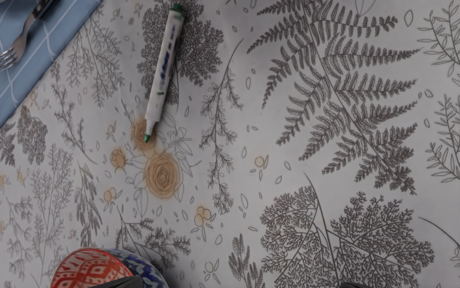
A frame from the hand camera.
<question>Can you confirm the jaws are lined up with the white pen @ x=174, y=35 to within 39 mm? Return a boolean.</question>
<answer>False</answer>
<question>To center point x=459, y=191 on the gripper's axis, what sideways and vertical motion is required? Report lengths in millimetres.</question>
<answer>123 mm to the right, 18 mm down.</answer>
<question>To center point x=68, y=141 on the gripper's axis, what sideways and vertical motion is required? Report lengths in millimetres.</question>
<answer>173 mm to the left, 69 mm down.</answer>
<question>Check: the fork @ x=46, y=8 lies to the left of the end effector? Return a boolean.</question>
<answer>True</answer>
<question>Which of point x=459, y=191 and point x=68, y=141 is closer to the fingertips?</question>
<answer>Point x=459, y=191.</answer>
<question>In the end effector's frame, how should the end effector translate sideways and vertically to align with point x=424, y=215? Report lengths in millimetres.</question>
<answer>109 mm to the right, 35 mm down.</answer>
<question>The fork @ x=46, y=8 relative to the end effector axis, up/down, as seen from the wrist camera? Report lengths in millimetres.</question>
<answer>56 mm up.</answer>
